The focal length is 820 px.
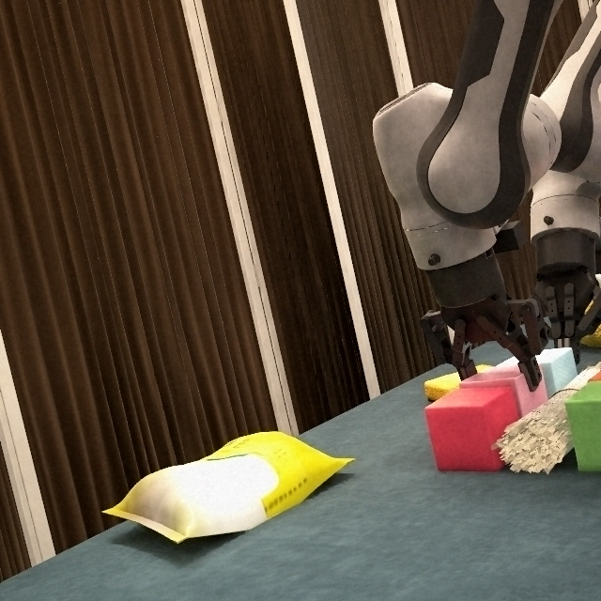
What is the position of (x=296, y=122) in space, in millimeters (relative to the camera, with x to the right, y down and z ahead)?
(-10, -405, 1868)

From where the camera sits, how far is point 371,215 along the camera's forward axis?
150.3 centimetres

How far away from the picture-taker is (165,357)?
1414 millimetres

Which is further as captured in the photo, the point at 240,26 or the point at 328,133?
the point at 240,26

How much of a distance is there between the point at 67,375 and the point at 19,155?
34.6cm

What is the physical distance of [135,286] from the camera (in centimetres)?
139.2

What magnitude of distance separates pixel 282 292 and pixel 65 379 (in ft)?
1.748

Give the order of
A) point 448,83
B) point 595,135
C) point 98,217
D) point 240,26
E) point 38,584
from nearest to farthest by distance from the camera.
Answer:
point 38,584 < point 595,135 < point 98,217 < point 240,26 < point 448,83

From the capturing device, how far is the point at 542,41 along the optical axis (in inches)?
26.06

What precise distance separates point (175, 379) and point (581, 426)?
2.668 ft

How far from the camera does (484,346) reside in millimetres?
1536

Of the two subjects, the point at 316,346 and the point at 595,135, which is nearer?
the point at 595,135

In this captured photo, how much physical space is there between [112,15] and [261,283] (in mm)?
547

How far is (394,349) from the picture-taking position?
1.513m

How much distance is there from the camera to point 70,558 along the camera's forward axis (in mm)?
854

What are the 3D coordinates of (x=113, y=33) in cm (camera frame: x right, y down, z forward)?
(-32.1, -45.7, 140.4)

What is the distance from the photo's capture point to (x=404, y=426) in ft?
3.549

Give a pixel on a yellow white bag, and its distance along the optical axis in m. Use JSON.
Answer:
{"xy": [268, 476], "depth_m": 0.857}
